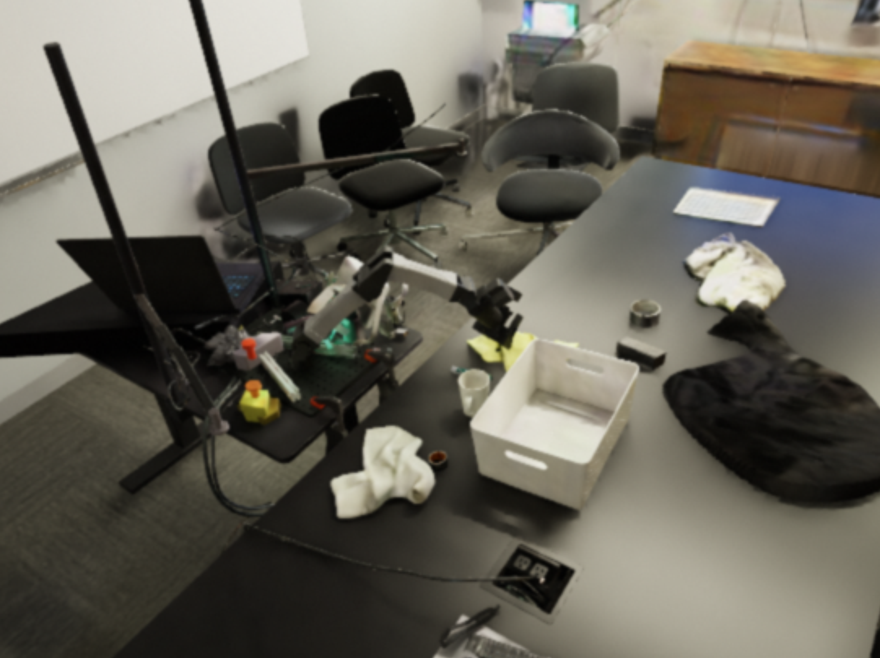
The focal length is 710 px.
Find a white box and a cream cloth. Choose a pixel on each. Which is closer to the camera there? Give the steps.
White box: at (514, 431), depth ~ 183.1 cm
Cream cloth: at (732, 281), depth ~ 222.7 cm
Compare the depths: 183.1 < 222.7
Closer to the camera: white box
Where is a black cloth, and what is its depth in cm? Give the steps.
Pixel: (825, 434)
Edges: (713, 363), (877, 492)
Apparent size = sqrt((877 - 713)**2 + (492 - 363)**2) = 209 px
Real size ~ 50.0 cm
Depth = focal length * real size / apparent size = 710 * 50.0 / 209 = 169.9 cm
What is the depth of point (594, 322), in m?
2.19
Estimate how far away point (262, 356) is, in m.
2.01
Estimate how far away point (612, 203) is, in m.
2.80
